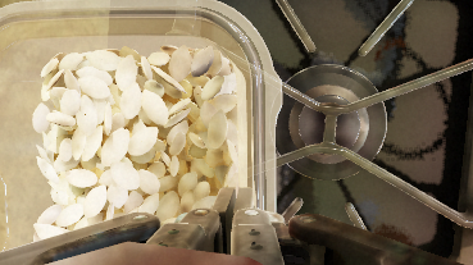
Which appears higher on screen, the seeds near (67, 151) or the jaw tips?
The seeds near (67, 151).
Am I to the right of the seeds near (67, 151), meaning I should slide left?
Yes.
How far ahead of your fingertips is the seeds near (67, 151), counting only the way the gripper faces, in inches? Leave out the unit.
0.6
